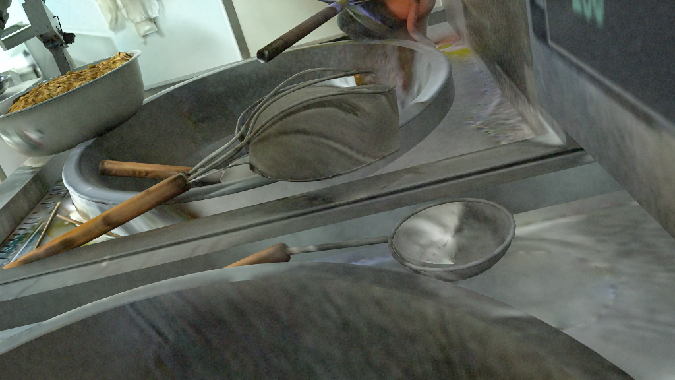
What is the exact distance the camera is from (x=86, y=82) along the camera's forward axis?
127.4 centimetres

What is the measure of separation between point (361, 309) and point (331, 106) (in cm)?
34.4

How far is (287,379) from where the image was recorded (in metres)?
0.64

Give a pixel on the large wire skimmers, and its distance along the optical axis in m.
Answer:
(325, 146), 0.828 m

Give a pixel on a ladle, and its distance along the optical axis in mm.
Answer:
(113, 169), 1189 mm

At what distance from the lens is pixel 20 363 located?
677 mm

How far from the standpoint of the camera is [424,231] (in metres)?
0.71

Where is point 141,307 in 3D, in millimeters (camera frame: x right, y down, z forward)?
(-224, 134, 696)

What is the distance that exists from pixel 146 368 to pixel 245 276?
0.501 feet

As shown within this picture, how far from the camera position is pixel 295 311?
0.65 m

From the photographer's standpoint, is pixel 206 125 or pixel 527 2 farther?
pixel 206 125

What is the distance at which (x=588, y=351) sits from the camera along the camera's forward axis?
464 mm

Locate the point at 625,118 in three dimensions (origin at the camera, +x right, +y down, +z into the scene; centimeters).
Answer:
(22.6, -5.6, 47.7)

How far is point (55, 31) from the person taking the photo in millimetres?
1476

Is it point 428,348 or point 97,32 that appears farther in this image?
point 97,32

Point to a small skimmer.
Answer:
[424,233]

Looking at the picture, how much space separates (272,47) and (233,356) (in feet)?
2.18

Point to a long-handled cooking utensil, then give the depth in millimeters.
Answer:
[282, 45], 1177 millimeters

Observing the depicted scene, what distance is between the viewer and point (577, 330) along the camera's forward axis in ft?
1.85

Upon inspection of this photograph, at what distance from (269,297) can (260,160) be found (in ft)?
0.81

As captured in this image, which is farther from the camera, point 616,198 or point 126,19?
point 126,19
